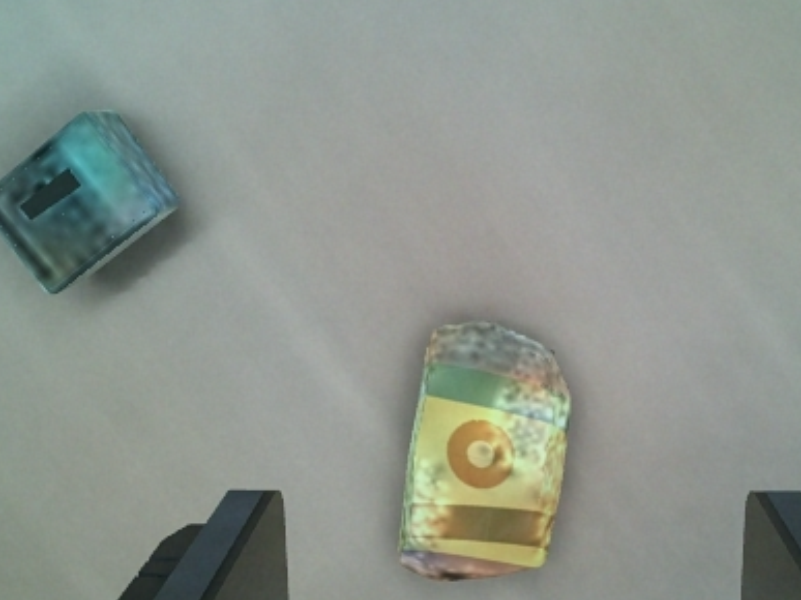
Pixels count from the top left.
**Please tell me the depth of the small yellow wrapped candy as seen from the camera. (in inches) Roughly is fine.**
Approximately 10 inches.

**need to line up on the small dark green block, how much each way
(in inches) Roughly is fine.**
That's 4 inches to the left and 1 inch up.

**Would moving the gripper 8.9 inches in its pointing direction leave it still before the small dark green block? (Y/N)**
N

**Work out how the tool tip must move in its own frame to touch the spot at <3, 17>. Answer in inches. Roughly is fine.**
In the end effector's own frame, reaching the spot at <3, 17> takes a move of 5 inches to the left, 3 inches up and 4 inches forward.

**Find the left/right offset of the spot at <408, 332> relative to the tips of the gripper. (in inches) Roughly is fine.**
For the spot at <408, 332>: 1 inch to the left.

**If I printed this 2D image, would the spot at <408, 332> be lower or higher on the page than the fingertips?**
The spot at <408, 332> is higher in the 2D image.

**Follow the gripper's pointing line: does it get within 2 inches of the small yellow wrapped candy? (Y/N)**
Y

